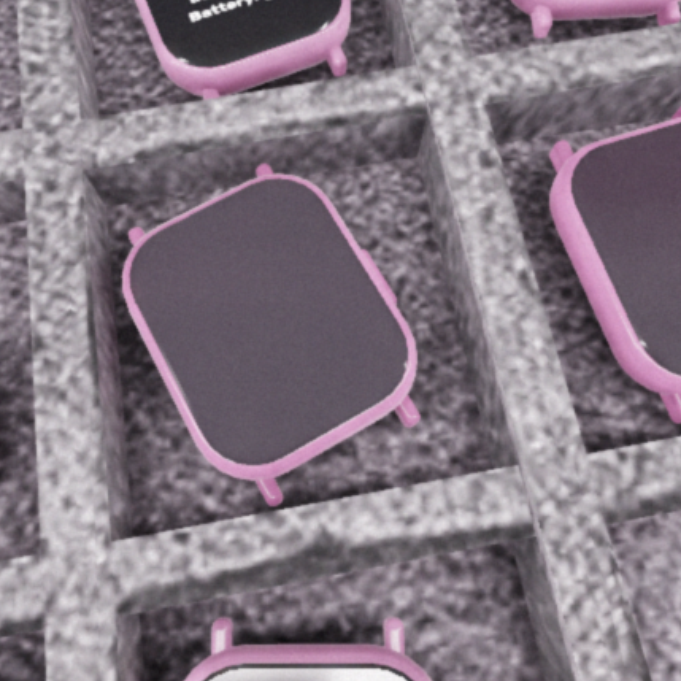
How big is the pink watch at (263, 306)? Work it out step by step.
Actual span ~ 4.4 cm
Endpoints: (210, 200), (333, 446)
Apparent span = sqrt((333 - 210)**2 + (446 - 200)**2) = 275 px
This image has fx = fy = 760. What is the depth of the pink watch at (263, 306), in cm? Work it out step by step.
Depth = focal length * actual span / apparent span = 760 * 4.4 / 275 = 12.2 cm
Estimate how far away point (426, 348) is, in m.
0.132
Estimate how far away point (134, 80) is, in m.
0.151
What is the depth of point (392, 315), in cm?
11.8
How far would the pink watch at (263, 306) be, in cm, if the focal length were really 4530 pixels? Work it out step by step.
Depth = focal length * actual span / apparent span = 4530 * 4.4 / 275 = 72.5 cm
